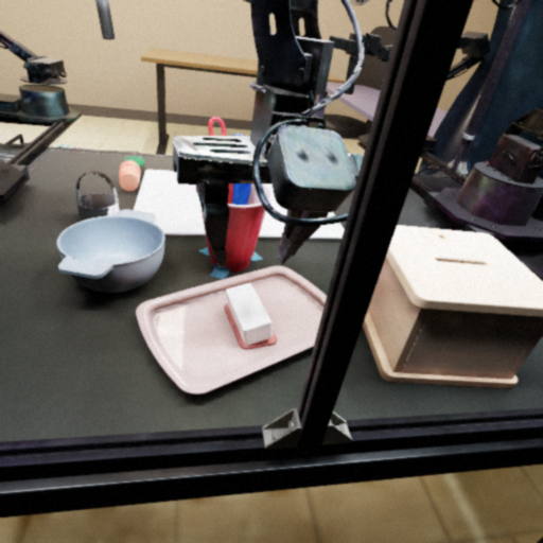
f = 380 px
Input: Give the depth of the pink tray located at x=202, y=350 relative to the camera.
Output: Close to 39.9 cm.
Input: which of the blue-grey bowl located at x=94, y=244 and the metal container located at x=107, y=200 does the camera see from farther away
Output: It would be the metal container.
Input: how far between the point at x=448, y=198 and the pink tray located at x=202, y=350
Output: Roughly 60.5 cm in a straight line.
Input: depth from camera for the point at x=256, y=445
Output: Approximately 30.2 cm.
